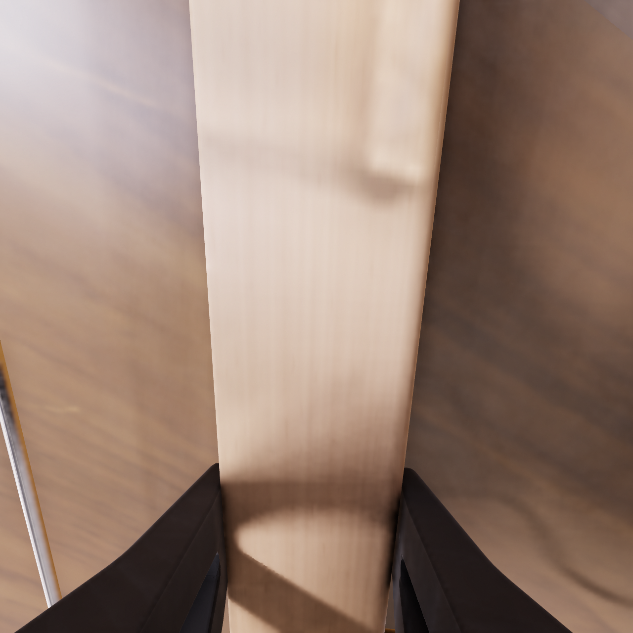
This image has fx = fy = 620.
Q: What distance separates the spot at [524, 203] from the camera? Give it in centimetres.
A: About 11.3 cm.
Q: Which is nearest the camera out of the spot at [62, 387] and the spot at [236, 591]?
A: The spot at [236, 591].
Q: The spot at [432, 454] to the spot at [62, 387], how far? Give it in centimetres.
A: About 8.4 cm.
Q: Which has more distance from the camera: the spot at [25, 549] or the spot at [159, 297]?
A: The spot at [25, 549].
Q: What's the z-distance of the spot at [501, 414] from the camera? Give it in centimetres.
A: About 13.5 cm.
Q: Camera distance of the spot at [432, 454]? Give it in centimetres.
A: About 14.1 cm.
